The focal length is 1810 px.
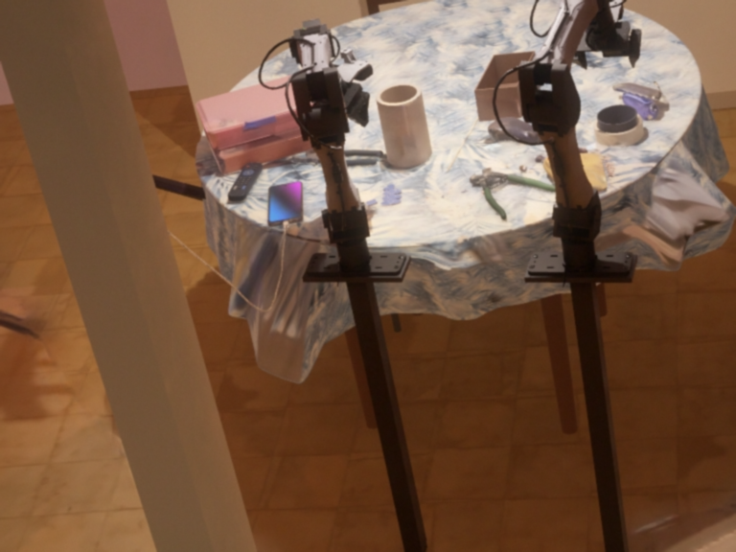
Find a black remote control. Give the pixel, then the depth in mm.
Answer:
(245,185), 4029 mm

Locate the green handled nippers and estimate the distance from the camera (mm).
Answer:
(481,178), 3881 mm

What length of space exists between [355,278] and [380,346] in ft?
0.637

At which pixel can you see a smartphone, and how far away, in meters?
(281, 200), 3.963 meters

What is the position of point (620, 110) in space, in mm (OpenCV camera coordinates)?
(554, -363, 3975)

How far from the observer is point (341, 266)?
11.970 ft

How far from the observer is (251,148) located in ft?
13.489

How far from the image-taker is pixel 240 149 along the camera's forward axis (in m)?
4.108

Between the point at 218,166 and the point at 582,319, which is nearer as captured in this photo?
the point at 582,319

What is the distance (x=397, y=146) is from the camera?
13.068ft

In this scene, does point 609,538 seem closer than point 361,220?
No

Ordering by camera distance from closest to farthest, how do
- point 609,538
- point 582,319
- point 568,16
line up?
point 568,16
point 582,319
point 609,538

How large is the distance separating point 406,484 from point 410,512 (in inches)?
3.18

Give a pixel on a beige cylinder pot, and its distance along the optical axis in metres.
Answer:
[400, 149], 3.986 metres

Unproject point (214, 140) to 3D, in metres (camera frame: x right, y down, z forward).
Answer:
(-0.348, -0.306, 4.095)

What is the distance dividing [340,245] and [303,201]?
364mm

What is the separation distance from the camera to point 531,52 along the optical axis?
419.2 centimetres

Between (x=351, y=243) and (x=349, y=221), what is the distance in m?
0.046

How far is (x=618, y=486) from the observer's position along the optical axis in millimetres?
3831

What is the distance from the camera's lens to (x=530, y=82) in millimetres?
3267

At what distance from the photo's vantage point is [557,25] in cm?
330.3
